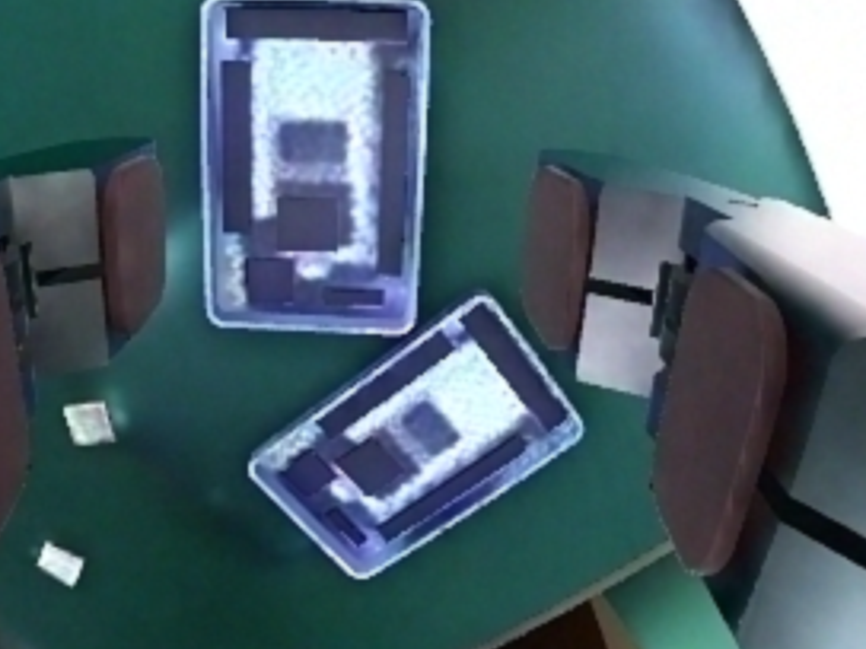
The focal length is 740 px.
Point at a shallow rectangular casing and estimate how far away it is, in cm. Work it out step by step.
Location: (358, 144)
Edges: (201, 163), (423, 163)
Apparent span = 423 - 201 = 222 px
Real span ≈ 6.6 cm
Depth = focal length * real span / apparent span = 740 * 6.6 / 222 = 22.0 cm
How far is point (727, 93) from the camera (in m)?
0.199
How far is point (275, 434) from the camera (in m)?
0.252
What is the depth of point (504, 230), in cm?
22.1
